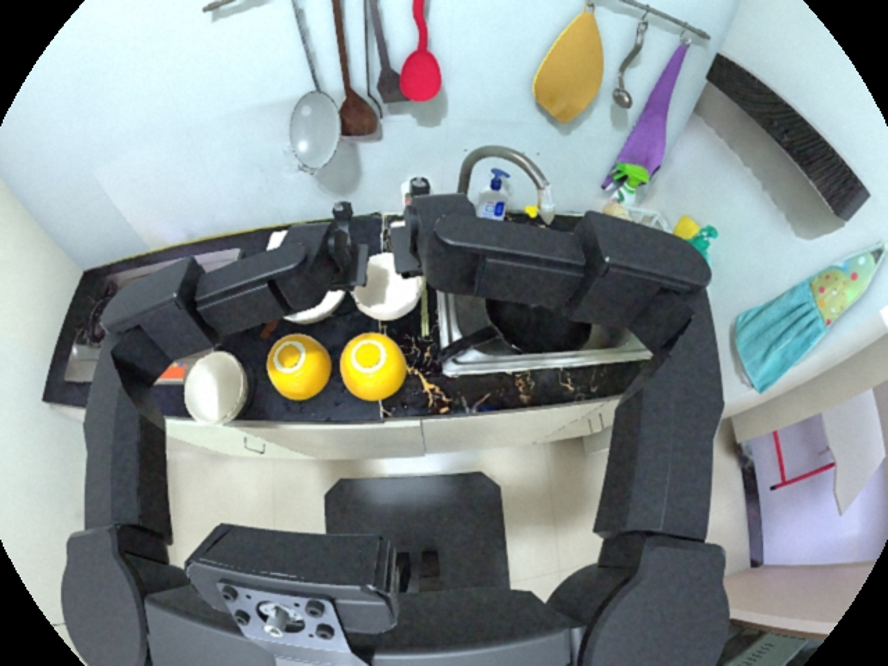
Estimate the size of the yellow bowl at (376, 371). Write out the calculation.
Actual span ≈ 13.2 cm
Edges: (348, 342), (396, 391)
Apparent span = √((396 − 348)² + (391 − 342)²) = 69 px
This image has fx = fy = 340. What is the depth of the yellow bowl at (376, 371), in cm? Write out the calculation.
Distance from the camera = focal length × actual span / apparent span = 340 × 13.2 / 69 = 65.0 cm
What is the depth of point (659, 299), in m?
0.314
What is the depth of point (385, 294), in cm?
61.8
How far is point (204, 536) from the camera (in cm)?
107.5
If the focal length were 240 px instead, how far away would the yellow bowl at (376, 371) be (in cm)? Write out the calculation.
Distance from the camera = focal length × actual span / apparent span = 240 × 13.2 / 69 = 45.9 cm
